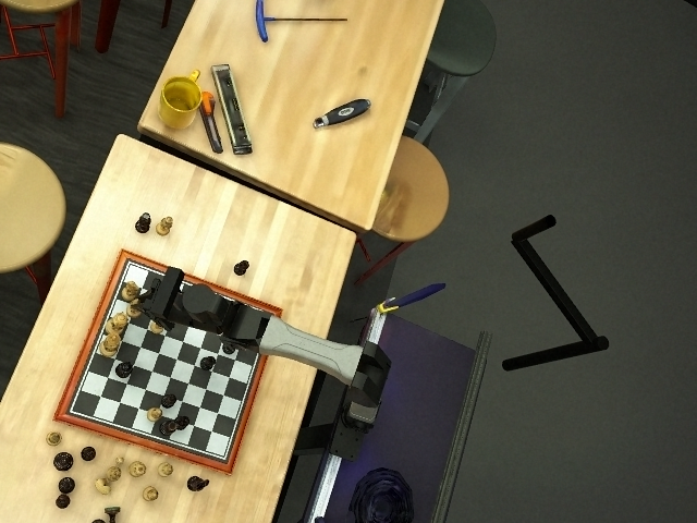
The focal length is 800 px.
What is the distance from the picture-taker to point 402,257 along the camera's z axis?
307.8 cm

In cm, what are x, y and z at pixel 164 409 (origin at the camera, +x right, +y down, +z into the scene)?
(-37.7, 30.3, 164.4)

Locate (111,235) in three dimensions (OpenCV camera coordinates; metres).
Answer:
(-0.506, -0.055, 1.710)

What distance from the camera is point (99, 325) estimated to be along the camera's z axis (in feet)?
5.37

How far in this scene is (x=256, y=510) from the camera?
168.2cm

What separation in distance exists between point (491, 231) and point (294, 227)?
5.062 feet

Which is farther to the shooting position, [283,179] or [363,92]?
[363,92]

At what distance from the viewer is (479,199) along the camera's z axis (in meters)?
3.27

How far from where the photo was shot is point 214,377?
169.7cm

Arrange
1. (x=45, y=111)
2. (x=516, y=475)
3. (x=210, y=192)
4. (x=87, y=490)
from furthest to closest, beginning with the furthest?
(x=516, y=475) > (x=45, y=111) > (x=210, y=192) > (x=87, y=490)

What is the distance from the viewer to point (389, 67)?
2083mm

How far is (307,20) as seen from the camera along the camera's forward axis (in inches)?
79.39

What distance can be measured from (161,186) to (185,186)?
0.174ft

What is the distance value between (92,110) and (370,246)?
1.11 meters

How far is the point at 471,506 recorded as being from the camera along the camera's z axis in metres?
2.91

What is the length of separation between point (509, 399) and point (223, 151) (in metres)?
1.71

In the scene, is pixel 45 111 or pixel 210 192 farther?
pixel 45 111
